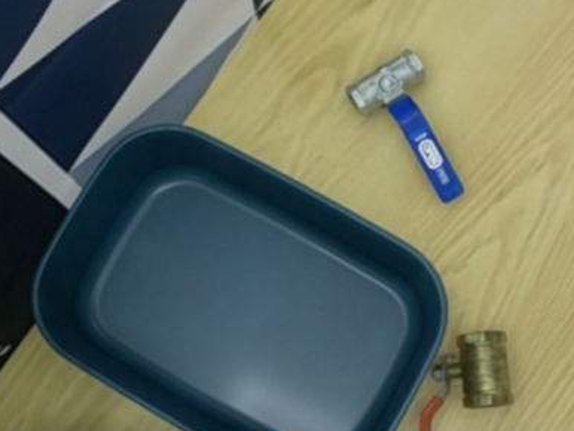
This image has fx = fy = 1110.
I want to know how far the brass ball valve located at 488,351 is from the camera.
69.9cm
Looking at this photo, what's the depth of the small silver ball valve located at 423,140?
73.8cm
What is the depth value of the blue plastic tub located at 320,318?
74.2cm
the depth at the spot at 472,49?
77.2cm
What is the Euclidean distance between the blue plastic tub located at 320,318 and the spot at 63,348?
16.9cm
